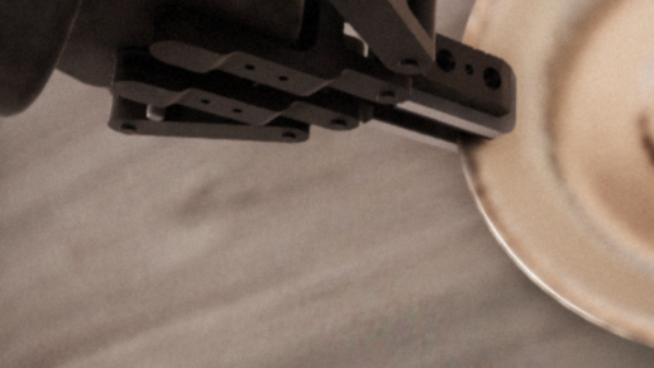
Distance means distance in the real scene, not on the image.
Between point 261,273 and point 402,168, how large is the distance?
0.06 metres

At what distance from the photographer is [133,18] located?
0.21 m

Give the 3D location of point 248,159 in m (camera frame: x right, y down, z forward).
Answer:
(-0.028, -0.009, 0.331)

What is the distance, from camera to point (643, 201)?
263 mm

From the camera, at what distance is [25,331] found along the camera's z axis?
0.35 metres

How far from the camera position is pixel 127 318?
33.3cm

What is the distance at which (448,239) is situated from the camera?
0.29m

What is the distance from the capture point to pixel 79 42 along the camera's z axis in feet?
0.74

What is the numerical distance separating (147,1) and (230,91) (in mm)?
39

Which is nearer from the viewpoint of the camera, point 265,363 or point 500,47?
point 500,47

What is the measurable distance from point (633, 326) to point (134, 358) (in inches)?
6.93

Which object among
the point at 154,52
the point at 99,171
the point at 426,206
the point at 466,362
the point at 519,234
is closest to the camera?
the point at 154,52

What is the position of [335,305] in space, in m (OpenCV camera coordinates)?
(0.003, 0.039, 0.298)

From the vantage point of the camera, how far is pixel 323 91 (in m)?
0.26

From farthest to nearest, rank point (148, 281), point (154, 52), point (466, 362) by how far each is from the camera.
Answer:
point (148, 281), point (466, 362), point (154, 52)

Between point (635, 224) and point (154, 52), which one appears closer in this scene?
point (154, 52)

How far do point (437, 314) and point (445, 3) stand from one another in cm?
10.7

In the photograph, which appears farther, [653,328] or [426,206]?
[426,206]

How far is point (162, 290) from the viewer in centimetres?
33.0

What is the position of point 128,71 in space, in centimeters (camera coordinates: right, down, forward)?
(-4.8, -2.7, 22.6)

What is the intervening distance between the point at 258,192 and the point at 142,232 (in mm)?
49

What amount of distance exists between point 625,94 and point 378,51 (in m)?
0.10

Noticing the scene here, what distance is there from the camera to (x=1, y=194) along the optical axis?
38.1 centimetres
